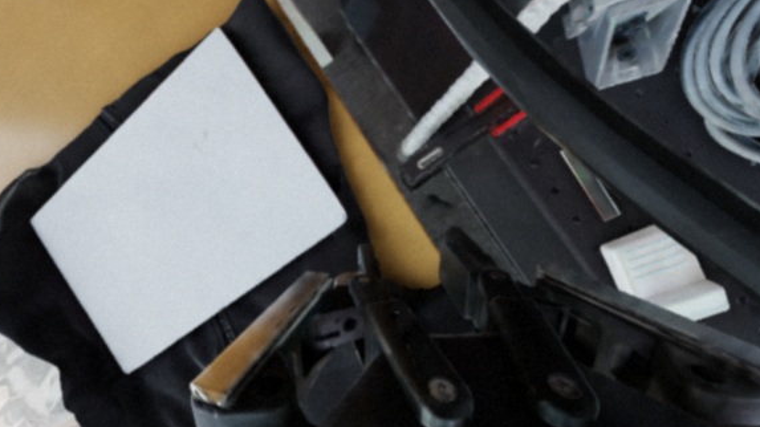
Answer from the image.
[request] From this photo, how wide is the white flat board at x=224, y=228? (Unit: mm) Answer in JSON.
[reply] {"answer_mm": 199}
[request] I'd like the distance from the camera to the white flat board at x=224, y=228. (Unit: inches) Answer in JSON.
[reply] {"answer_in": 11.8}
